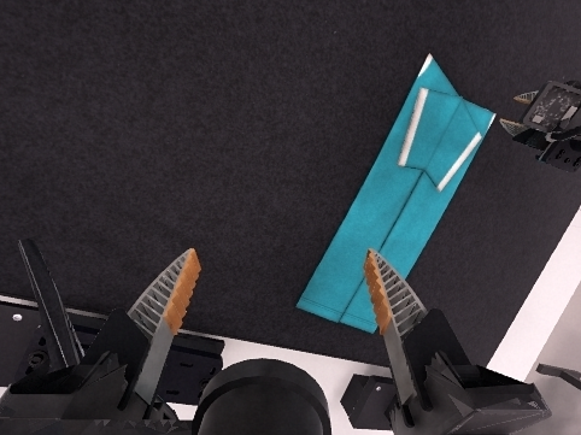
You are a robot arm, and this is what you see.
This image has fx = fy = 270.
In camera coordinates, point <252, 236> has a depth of 36.8 cm.
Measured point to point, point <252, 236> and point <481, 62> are 44.1 cm apart.
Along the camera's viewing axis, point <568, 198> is 56.3 cm out.
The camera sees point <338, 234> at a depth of 40.3 cm.
